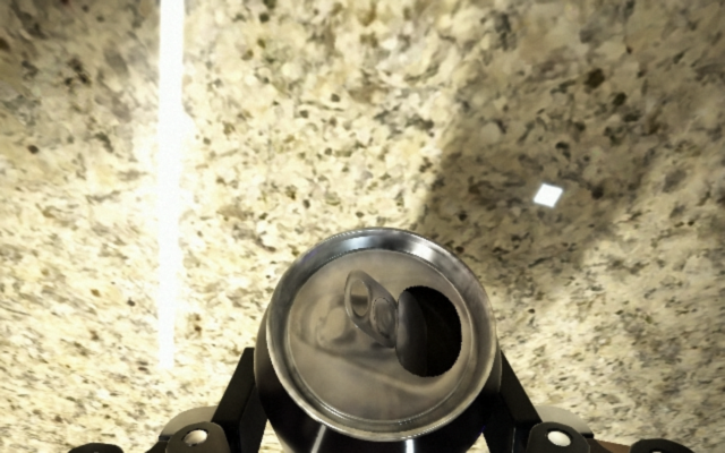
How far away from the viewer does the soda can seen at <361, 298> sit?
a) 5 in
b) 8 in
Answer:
a) 5 in
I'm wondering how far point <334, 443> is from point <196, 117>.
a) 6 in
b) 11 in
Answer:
a) 6 in
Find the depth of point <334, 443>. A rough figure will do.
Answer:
4 in
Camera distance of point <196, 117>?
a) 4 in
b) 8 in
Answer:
b) 8 in
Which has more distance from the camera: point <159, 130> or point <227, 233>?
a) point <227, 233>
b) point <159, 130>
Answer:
a) point <227, 233>
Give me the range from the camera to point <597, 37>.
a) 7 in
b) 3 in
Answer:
a) 7 in
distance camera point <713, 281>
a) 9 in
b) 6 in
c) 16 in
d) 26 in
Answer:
a) 9 in
